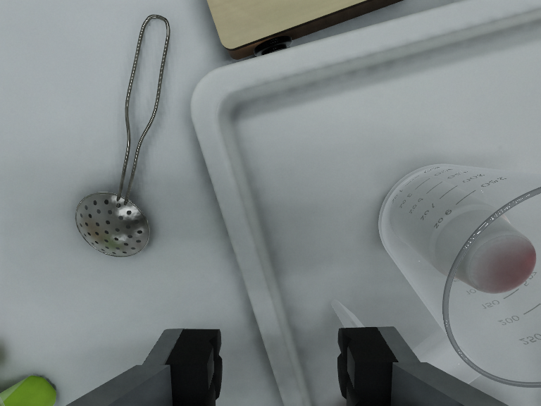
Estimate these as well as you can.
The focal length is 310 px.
Q1. What is the depth value of the point at <313, 80>?
A1. Depth: 0.166 meters.

Q2. dist the steel skimmer ladle located at <101, 197> to the point at <380, 249>?
A2. Just about 0.175 meters.

Q3. I want to know how far the steel skimmer ladle located at <101, 197> is from the camera.
A3. It's roughly 0.183 meters from the lens.

Q4. The point at <313, 80> from the point at <263, 87>, distance?
A4. Roughly 0.030 meters.

